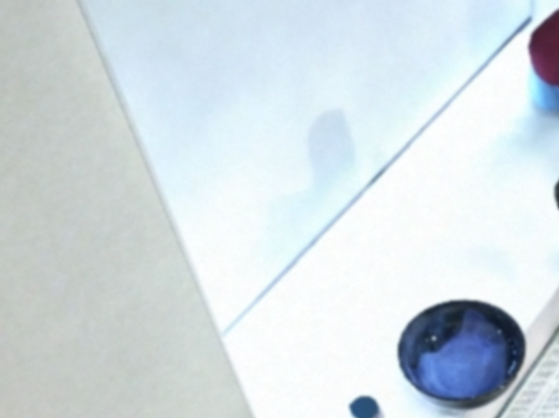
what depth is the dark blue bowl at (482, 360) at Looks like 1.20 meters.
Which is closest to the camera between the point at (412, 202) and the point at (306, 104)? The closer one is the point at (306, 104).
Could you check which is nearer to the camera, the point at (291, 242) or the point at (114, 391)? That's the point at (114, 391).
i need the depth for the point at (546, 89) 1.59 meters.
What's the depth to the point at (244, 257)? It's about 1.27 meters away.
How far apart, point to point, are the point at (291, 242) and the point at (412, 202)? They're about 0.28 meters apart.
